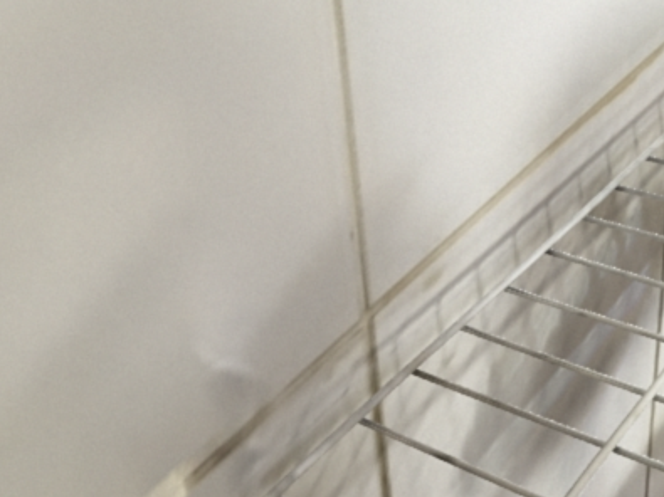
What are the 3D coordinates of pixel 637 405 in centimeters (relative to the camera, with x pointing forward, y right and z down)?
(39.4, 10.8, 5.6)

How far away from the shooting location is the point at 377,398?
1.345 feet

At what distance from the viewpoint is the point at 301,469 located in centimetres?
38.2

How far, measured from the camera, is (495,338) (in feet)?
1.45

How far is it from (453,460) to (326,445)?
0.145 ft

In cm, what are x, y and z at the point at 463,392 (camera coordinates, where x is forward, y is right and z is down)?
(41.5, 4.9, 5.3)

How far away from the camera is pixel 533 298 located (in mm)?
463

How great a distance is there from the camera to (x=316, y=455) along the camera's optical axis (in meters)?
0.39

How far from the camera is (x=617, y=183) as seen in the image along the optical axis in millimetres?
532

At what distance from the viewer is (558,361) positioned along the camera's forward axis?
0.42 meters

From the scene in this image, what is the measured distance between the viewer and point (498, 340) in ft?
1.44

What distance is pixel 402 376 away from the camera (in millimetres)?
420

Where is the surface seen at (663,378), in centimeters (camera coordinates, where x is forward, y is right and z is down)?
(40.6, 12.1, 4.7)
